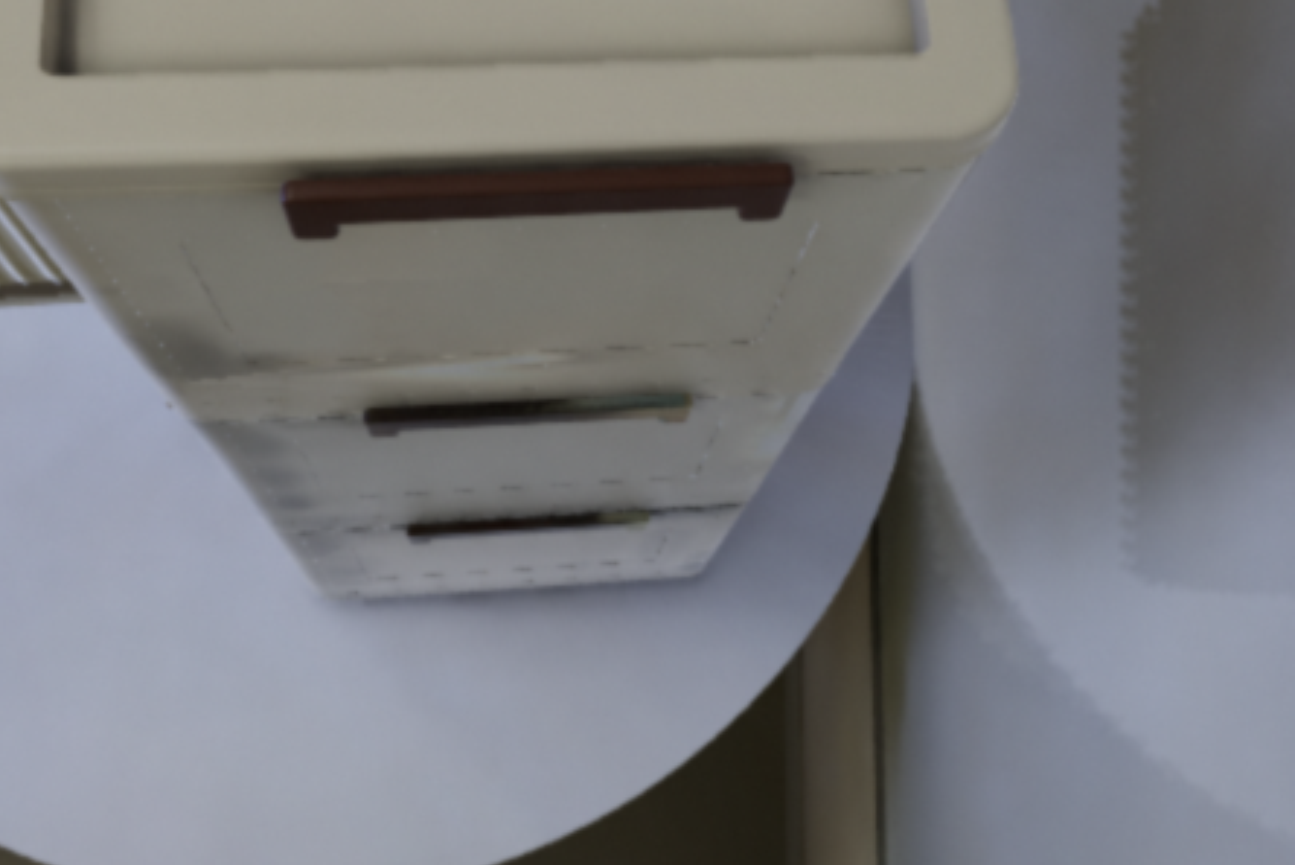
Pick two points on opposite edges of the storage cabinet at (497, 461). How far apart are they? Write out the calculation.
True size ≈ 26.9 cm
Edges: (230, 475), (782, 447)
Size in the image = √((782 - 230)² + (475 - 447)²) = 553 px
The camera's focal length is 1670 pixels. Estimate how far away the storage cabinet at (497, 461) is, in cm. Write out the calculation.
Depth = focal length × true size / size in the image = 1670 × 26.9 / 553 = 81.2 cm
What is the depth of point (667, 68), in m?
0.460
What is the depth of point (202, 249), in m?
0.501
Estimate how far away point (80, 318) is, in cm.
123.1
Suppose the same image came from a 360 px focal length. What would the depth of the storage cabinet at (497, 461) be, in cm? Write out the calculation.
Depth = focal length × true size / size in the image = 360 × 26.9 / 553 = 17.5 cm
